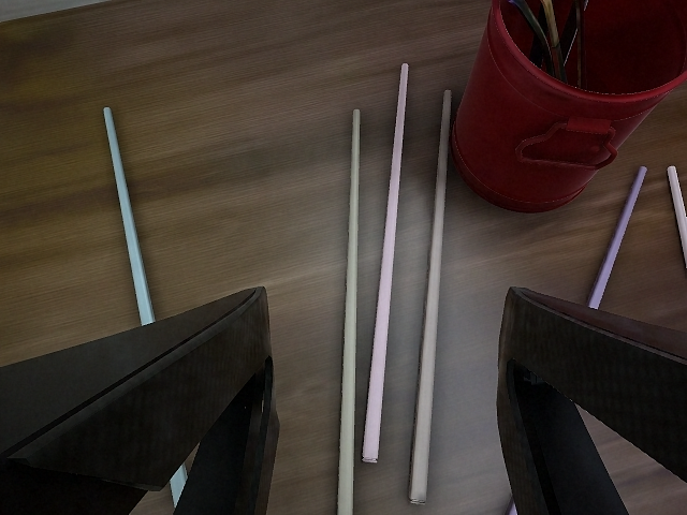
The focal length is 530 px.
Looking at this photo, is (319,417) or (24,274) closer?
(319,417)

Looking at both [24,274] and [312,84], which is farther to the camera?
[312,84]

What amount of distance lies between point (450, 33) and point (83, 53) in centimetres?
23.7

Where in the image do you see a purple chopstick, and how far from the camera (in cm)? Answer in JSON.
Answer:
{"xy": [608, 258], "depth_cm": 29.3}

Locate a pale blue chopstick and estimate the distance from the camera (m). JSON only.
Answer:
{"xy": [141, 287], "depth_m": 0.282}

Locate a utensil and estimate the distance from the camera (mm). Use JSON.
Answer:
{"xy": [553, 32], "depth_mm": 236}

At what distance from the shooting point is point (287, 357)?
0.278m

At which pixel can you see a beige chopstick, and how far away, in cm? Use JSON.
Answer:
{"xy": [434, 278], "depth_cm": 28.7}

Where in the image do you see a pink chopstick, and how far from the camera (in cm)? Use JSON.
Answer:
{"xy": [379, 351], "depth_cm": 27.3}

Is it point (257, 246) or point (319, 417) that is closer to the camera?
point (319, 417)

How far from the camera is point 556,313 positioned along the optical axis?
6.2 cm

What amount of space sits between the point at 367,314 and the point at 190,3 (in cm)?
23.8

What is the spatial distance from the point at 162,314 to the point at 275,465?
0.325ft

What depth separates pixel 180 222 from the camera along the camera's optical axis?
30.1cm

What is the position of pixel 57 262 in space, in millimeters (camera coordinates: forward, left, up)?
(292, 159, -3)

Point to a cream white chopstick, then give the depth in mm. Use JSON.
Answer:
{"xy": [683, 231], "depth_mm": 300}

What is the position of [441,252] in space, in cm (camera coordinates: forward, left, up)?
(29.3, -5.5, 0.3)

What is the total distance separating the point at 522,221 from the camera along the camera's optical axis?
0.305m

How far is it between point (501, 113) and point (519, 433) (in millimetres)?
199

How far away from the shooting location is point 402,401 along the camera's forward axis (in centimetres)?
27.2

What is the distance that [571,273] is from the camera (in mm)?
295

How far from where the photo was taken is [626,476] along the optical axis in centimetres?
26.3

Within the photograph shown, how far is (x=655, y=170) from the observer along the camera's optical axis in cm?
31.6
